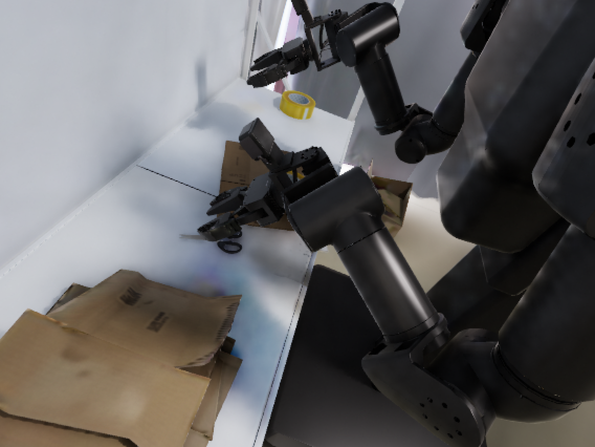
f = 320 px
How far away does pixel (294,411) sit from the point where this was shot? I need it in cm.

74.7

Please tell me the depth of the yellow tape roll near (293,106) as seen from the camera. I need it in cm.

114.0

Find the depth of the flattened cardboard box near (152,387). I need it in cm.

37.0

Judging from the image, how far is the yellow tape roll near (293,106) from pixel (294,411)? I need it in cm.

95.0

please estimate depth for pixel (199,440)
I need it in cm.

37.5

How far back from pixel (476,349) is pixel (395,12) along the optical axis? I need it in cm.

31.0

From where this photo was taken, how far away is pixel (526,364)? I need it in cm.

28.0

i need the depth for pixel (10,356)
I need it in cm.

34.0

